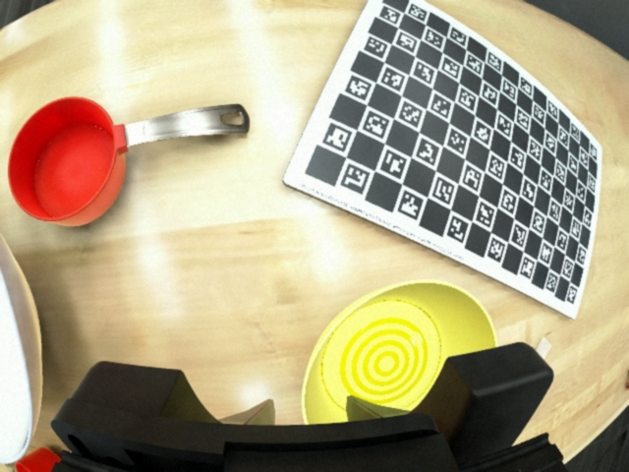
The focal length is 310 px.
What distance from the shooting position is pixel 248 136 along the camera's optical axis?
181mm

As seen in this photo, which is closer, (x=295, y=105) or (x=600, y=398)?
(x=295, y=105)

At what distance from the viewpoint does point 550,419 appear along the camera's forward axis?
223mm

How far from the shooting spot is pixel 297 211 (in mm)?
185

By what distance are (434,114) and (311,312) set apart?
0.520 feet

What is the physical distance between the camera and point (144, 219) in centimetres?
17.0

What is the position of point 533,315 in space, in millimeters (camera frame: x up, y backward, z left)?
(-69, -215, -190)

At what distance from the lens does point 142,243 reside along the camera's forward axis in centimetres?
17.0

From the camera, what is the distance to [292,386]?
182 mm

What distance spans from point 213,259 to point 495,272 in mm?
196

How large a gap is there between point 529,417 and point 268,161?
176 millimetres

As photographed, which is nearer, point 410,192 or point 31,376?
point 31,376

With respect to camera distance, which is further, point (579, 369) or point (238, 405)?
point (579, 369)

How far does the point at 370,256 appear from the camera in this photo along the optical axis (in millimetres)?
192

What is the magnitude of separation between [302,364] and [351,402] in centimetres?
6.2

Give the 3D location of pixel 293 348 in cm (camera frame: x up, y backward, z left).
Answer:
(-7.0, -18.3, 1.3)

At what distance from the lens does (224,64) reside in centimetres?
17.9
